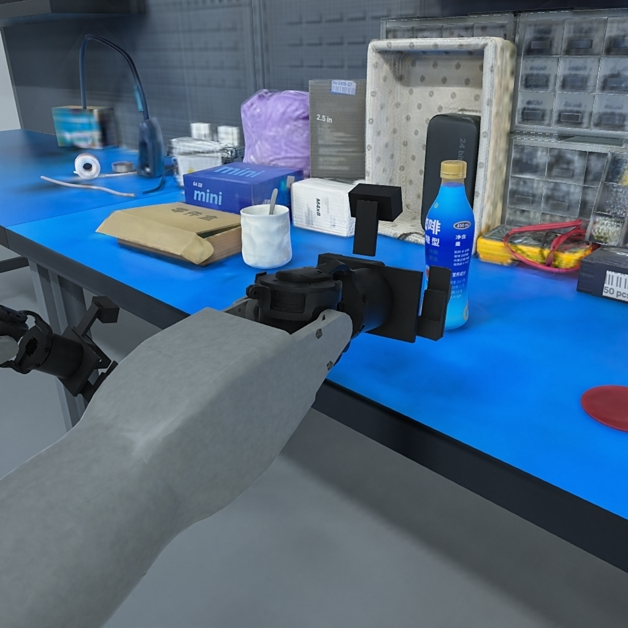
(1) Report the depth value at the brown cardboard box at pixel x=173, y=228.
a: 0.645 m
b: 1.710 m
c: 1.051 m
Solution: c: 1.051 m
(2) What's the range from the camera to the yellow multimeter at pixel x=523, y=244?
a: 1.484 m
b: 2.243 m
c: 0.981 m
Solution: c: 0.981 m
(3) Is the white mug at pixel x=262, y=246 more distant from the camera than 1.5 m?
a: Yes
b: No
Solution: b: No
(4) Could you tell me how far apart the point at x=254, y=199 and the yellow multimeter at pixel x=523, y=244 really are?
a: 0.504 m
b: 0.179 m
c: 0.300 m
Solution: a: 0.504 m
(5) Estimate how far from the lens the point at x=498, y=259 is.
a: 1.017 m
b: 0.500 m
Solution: a: 1.017 m
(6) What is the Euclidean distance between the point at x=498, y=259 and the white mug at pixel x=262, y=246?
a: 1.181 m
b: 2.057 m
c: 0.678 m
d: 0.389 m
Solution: d: 0.389 m
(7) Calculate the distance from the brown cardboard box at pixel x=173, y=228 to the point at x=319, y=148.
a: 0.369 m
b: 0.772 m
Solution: a: 0.369 m
